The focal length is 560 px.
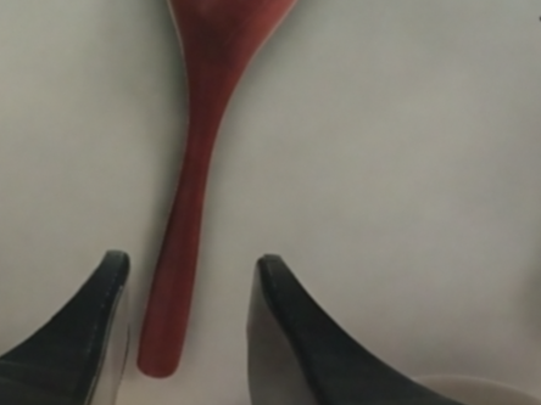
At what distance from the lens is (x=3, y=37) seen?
5.99 inches

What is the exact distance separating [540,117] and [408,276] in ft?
0.221

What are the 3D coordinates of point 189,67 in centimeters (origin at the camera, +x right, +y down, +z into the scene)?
(-2.1, -3.6, 14.4)

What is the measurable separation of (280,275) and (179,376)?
4.77 inches

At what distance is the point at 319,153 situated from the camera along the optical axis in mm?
165

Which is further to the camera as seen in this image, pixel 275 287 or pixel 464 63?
pixel 464 63

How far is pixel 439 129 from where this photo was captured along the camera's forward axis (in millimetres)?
159

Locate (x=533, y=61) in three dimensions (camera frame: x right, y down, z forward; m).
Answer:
(0.078, -0.039, 0.148)

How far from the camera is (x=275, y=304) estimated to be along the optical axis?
0.100 metres

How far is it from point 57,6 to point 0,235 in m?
0.089

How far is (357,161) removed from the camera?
0.542 feet

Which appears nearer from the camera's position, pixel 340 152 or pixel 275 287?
pixel 275 287

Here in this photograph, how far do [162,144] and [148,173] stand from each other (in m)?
0.011

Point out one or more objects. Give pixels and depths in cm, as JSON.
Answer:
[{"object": "dark red spoon", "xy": [233, 4], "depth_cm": 12.8}]

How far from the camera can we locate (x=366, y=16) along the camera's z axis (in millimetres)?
145

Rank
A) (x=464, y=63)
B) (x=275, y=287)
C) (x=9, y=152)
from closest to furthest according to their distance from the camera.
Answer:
(x=275, y=287) < (x=464, y=63) < (x=9, y=152)

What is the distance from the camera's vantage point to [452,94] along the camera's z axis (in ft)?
0.505

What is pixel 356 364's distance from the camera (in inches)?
3.21
